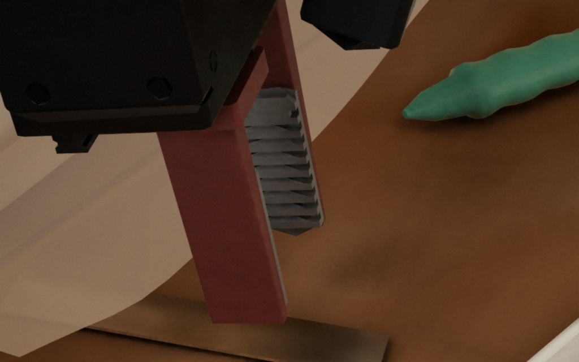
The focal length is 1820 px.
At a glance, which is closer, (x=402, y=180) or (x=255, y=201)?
(x=255, y=201)

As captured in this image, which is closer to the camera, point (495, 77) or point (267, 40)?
point (267, 40)

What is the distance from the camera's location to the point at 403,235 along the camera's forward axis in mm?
532

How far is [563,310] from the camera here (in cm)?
50.6

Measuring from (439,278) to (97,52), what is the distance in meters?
0.181

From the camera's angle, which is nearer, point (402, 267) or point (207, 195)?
point (207, 195)

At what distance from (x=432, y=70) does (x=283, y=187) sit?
5.70 inches

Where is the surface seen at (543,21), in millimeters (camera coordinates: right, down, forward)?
(89, -56, 638)

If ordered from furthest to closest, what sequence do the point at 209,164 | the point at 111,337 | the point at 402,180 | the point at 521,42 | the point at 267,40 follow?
1. the point at 521,42
2. the point at 402,180
3. the point at 111,337
4. the point at 267,40
5. the point at 209,164

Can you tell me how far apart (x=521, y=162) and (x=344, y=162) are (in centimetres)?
5.5

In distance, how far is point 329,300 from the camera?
1.659ft

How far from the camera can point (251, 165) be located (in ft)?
1.409

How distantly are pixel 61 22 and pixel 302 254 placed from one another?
0.580 ft

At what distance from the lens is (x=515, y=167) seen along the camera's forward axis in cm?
56.3

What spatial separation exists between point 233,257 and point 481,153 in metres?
0.149

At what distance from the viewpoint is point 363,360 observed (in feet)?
1.576

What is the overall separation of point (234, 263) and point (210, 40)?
89 mm

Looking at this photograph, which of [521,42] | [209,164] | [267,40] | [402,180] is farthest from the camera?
[521,42]

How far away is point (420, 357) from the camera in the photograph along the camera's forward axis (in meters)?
0.487

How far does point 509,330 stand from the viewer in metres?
0.498

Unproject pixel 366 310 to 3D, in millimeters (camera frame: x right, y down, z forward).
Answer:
(21, 36, 503)

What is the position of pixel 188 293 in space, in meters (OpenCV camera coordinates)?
(-0.028, 0.031, 0.506)

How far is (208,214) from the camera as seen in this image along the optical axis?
435mm
